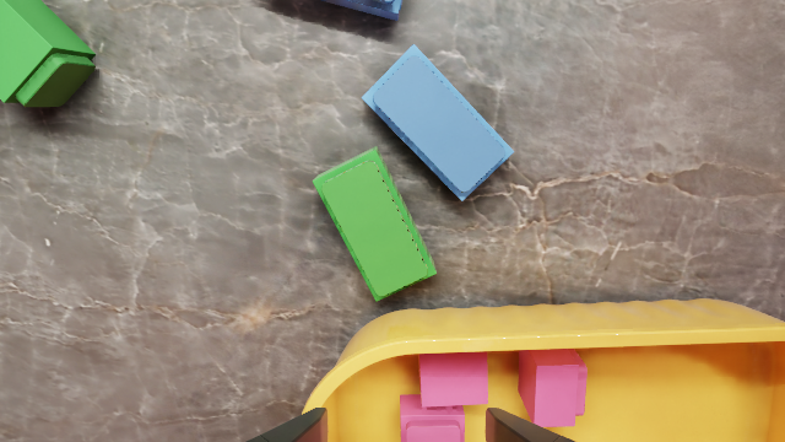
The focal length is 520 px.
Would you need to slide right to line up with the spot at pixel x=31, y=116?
No.

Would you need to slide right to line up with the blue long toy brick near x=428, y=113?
Yes.

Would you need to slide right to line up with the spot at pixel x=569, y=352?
Yes.

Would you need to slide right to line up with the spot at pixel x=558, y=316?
Yes.

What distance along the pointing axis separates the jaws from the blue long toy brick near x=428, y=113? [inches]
The remaining forward travel before the fingers are even with the blue long toy brick near x=428, y=113 is 2.9 in.

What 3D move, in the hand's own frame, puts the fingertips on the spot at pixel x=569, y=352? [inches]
Measured from the fingertips in the gripper's own frame, the spot at pixel x=569, y=352 lies 3.1 in to the right, 0.6 in down and 3.1 in forward.

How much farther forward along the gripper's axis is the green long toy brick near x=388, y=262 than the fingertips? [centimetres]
Ignoring sideways offset, the green long toy brick near x=388, y=262 is ahead of the fingertips along the tool axis by 7.6 cm.

